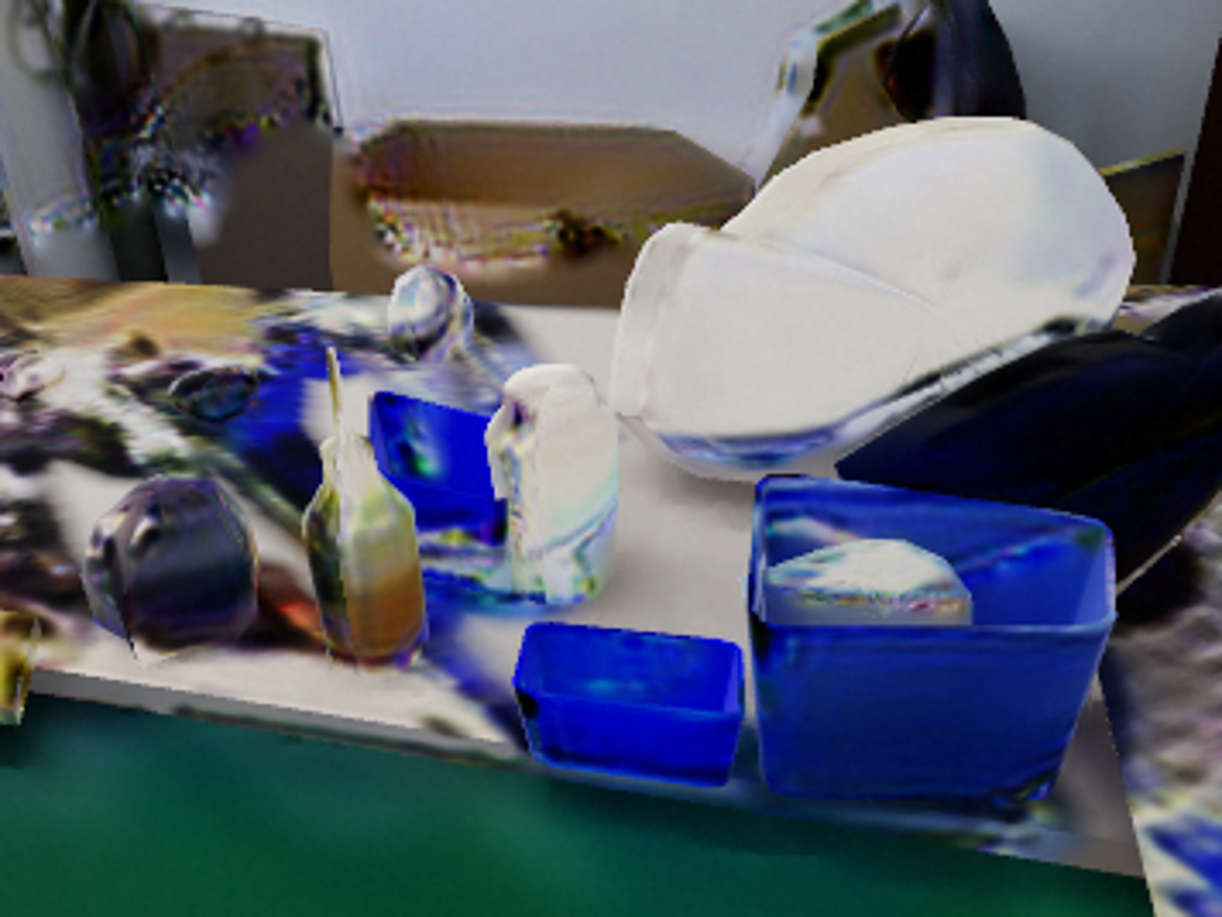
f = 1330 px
> Between the small blue bin at (x=578, y=702) and the large blue parts bin at (x=863, y=692), what's the distance? Tell me briefly.
I'd say 122 millimeters.
> What's the distance to the large blue parts bin at (x=863, y=692) from the camera position? Tell me briefly.
Approximately 551 millimeters.
> For this image, determine the depth of the small blue bin at (x=578, y=702). Tell me briefly.
Somewhere near 592 millimeters.
> Need the small blue bin at (x=578, y=702)'s length. Tell me briefly.
About 102 millimeters, I think.
> Tell me if the small blue bin at (x=578, y=702) is wider than 100 millimeters. (Y/N)
N
